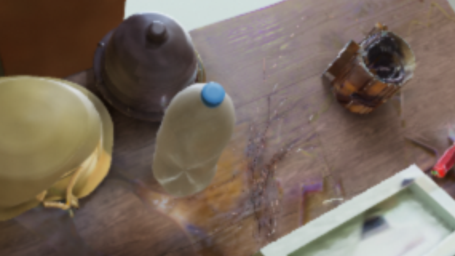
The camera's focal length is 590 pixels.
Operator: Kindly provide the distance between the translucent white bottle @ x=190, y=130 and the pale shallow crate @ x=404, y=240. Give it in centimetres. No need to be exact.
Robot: 50 cm
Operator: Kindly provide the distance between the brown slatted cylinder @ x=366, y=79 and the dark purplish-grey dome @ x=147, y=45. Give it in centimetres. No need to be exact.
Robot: 40 cm
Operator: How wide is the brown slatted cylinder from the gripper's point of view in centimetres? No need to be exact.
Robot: 17 cm
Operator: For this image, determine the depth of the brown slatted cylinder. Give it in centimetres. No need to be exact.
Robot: 108 cm
